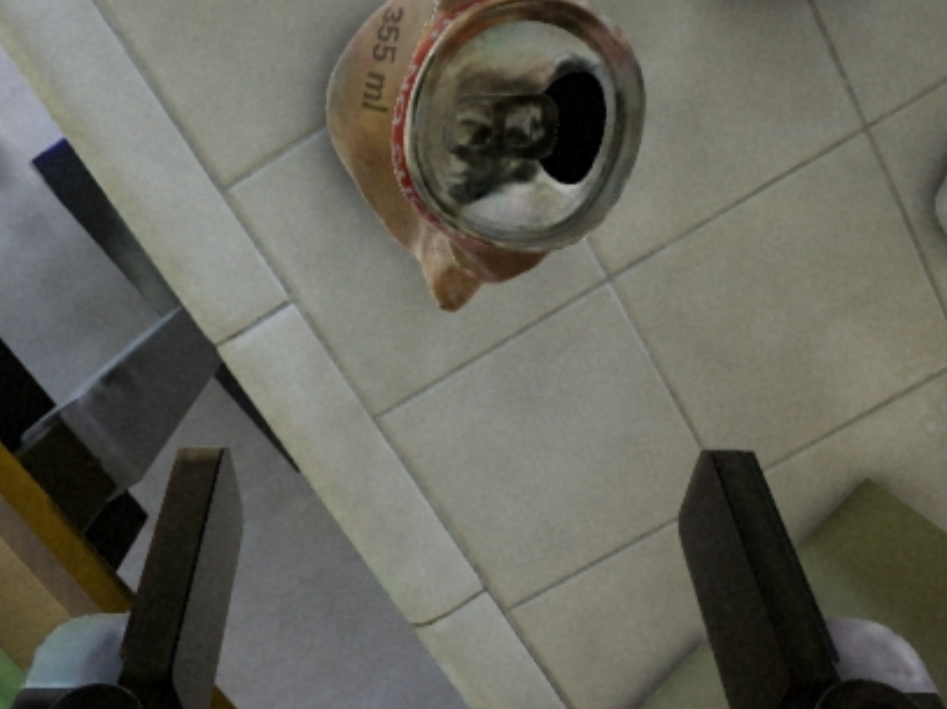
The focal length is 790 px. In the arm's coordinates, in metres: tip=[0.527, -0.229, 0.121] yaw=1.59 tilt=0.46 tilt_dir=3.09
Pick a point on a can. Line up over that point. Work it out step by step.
Can: at (549, 106)
Where the gripper would land: (413, 261)
Gap right in the image ≈ 0.022 m
Gap up in the image ≈ 0.056 m
Image right, in the arm's axes = (cos(yaw), sin(yaw)) = (cos(1.59), sin(1.59)) = (-0.019, 1.000)
Image up, in the arm's axes = (-sin(yaw), cos(yaw)) = (-1.000, -0.019)
Move = gap right × image right + gap up × image up = 0.022 × (-0.019, 1.000) + 0.056 × (-1.000, -0.019) = (-0.056, 0.021) m
New position = tip + move = (0.527, -0.229) + (-0.056, 0.021) = (0.471, -0.208) m
Distance to move = √((-0.056)² + 0.021²) = 0.060 m
Lined up to begin with (within 0.02 m)? 0.060 ≥ 0.02, so no
